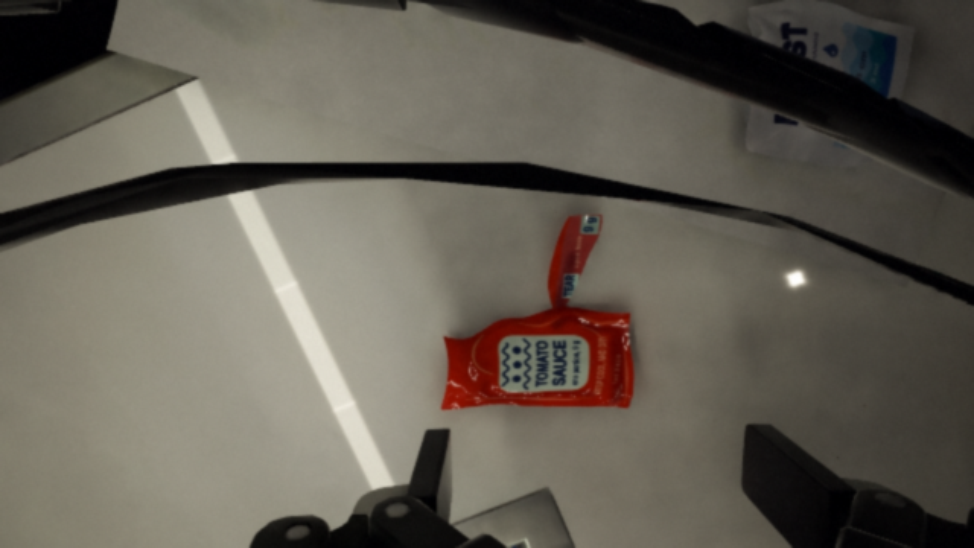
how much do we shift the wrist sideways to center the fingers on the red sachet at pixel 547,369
Left: 1.1 cm
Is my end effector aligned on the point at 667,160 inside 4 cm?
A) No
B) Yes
A
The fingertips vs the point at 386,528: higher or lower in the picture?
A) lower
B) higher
B
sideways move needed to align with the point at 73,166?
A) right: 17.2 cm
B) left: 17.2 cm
B
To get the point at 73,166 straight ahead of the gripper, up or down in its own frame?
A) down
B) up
B
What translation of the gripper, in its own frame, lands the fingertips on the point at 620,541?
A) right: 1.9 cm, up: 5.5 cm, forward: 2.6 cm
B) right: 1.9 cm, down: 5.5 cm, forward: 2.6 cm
B
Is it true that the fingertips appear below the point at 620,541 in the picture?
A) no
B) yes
A
